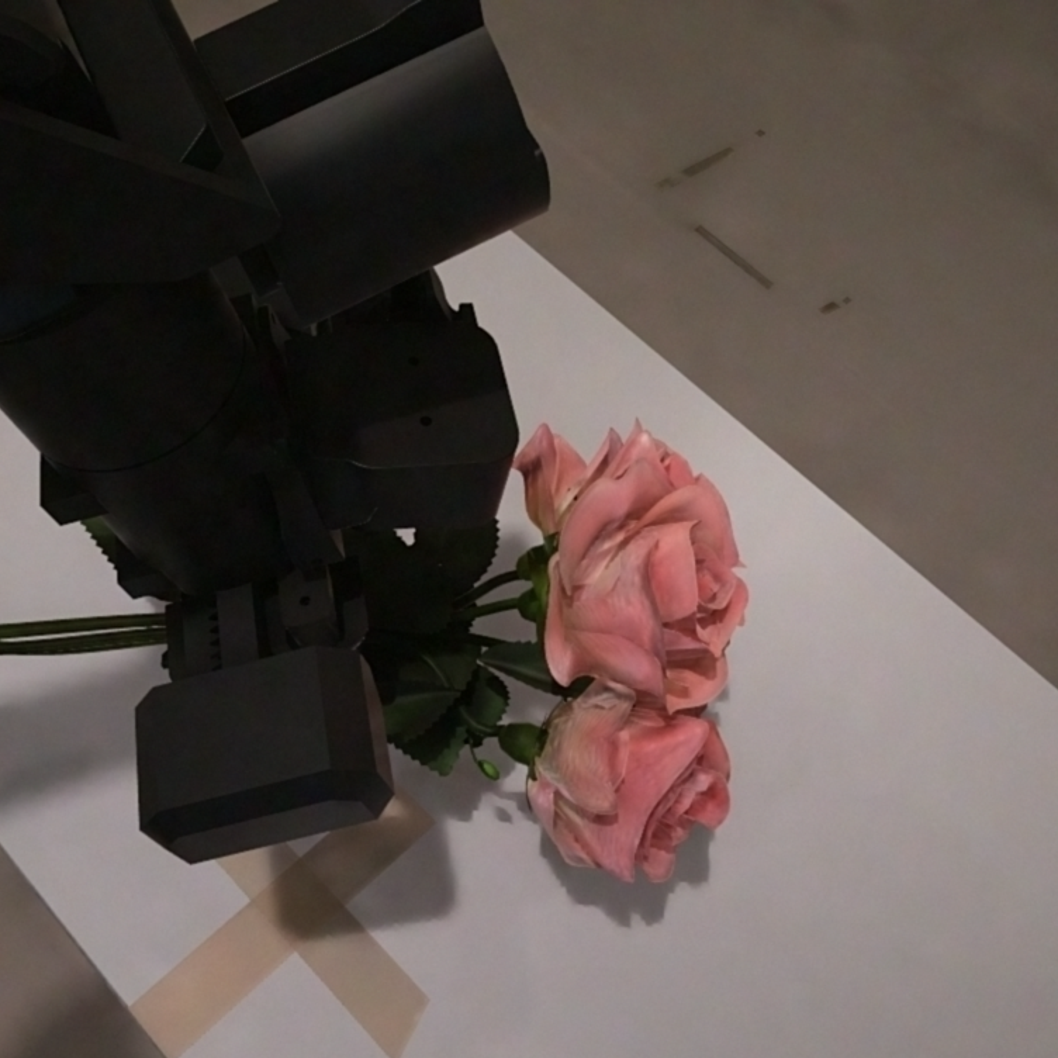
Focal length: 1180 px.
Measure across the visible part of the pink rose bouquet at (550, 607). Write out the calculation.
Physical size ~ 15.4 cm
Edge pixels: (530, 437), (581, 866)
Apparent size = sqrt((581 - 530)**2 + (866 - 437)**2) = 432 px
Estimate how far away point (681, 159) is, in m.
1.893
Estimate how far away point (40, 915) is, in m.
1.120
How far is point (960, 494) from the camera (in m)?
1.609
